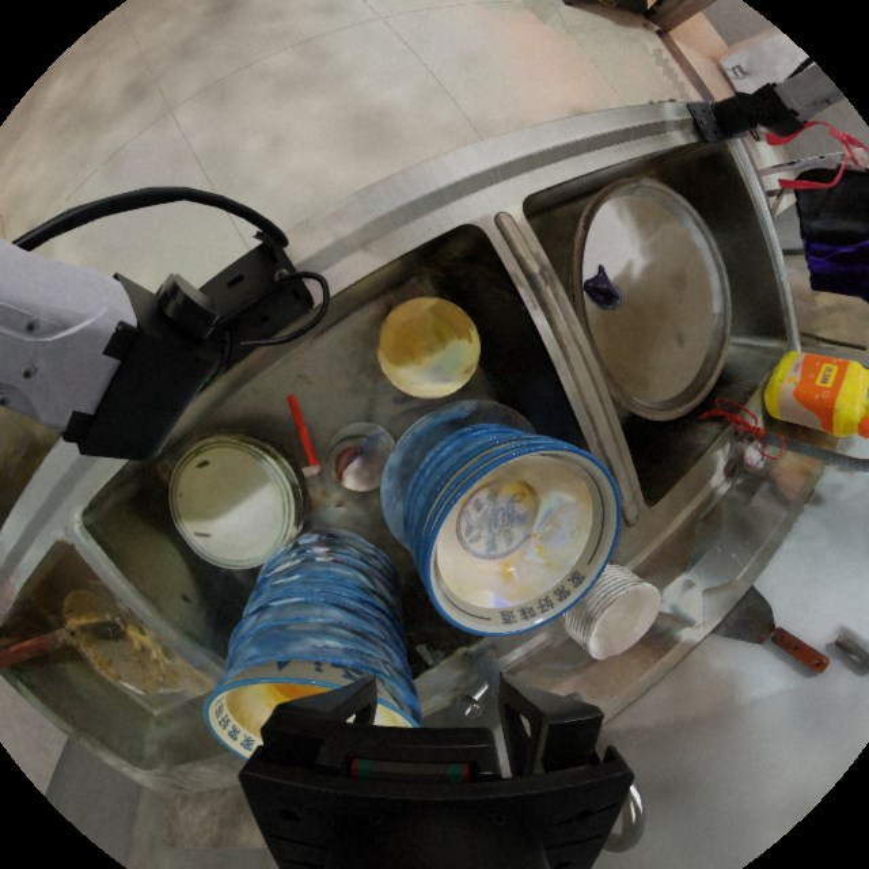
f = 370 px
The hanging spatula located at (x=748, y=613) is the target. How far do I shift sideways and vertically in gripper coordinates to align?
Right 399 mm / down 87 mm.

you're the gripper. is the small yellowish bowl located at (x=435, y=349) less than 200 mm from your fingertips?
No.

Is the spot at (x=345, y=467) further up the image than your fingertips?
Yes.

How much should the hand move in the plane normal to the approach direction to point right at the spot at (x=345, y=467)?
Left 128 mm / up 114 mm.

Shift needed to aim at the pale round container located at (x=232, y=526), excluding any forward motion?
Left 274 mm / up 29 mm.

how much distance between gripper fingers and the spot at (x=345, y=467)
391 mm.

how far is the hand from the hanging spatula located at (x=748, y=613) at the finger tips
441 mm.

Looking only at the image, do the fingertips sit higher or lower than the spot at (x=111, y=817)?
Higher.

